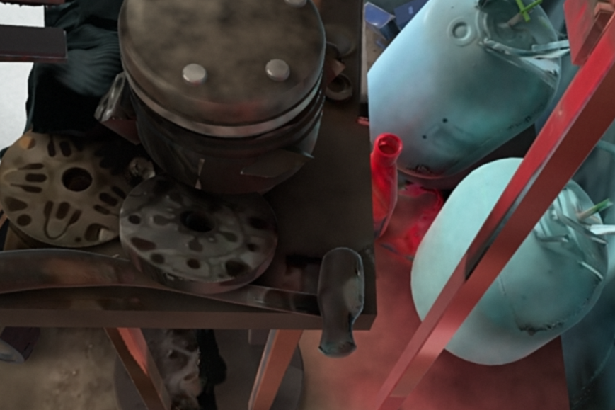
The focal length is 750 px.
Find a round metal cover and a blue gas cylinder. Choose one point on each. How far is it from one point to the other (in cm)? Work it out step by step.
Round metal cover: at (192, 46), depth ≈ 42.4 cm
Blue gas cylinder: at (495, 85), depth ≈ 105.1 cm
Difference across the image ≈ 30.0 cm
Depth difference = 105.1 − 42.4 = 62.7 cm
Distance = √(difference across the image² + depth difference²) = √(30.0² + 62.7²) = 69.5 cm
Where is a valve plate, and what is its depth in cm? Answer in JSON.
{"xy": [91, 215], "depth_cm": 51.1}
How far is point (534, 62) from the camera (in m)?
1.067
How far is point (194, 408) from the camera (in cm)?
106.7
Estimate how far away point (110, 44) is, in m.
0.517
